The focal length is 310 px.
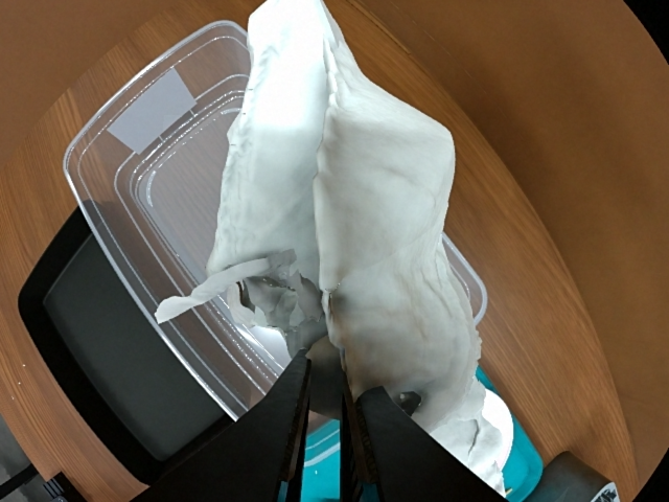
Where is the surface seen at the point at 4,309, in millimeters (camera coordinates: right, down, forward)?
(-475, 84, 255)

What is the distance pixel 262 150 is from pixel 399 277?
0.05 m

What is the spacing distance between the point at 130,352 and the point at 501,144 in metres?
0.47

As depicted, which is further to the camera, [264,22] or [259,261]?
[259,261]

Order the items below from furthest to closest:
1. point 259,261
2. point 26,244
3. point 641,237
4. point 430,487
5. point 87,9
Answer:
point 26,244 → point 87,9 → point 641,237 → point 259,261 → point 430,487

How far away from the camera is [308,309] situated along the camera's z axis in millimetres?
94

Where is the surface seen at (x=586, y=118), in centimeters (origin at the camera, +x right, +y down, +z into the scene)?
(21.0, -11.0, 17.9)

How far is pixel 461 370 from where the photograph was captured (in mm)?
72

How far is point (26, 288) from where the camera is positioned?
0.23 m

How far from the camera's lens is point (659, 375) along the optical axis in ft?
0.69

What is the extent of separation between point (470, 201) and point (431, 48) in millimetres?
179

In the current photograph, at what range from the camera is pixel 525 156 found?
0.28m

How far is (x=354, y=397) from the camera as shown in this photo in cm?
6.1

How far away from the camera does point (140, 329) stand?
0.890 ft

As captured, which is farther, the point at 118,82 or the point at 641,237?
the point at 118,82

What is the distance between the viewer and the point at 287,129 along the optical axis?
83 millimetres

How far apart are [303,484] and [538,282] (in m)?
0.35
